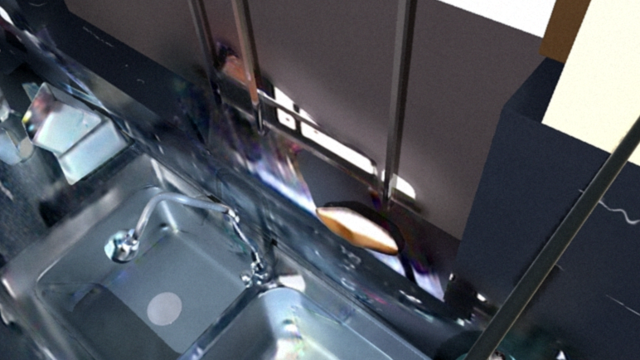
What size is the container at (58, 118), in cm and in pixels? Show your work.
Physical size ~ 14.4 cm
Opposite edges: (29, 107), (82, 137)
Size in the image = sqrt((82 - 29)**2 + (137 - 107)**2) = 61 px
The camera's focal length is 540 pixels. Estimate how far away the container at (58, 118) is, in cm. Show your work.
Depth = focal length * physical size / size in the image = 540 * 14.4 / 61 = 127.5 cm
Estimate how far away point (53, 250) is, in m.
1.208
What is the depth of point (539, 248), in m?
0.583
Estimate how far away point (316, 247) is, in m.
1.019
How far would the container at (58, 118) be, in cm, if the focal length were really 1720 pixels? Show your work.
Depth = focal length * physical size / size in the image = 1720 * 14.4 / 61 = 406.0 cm
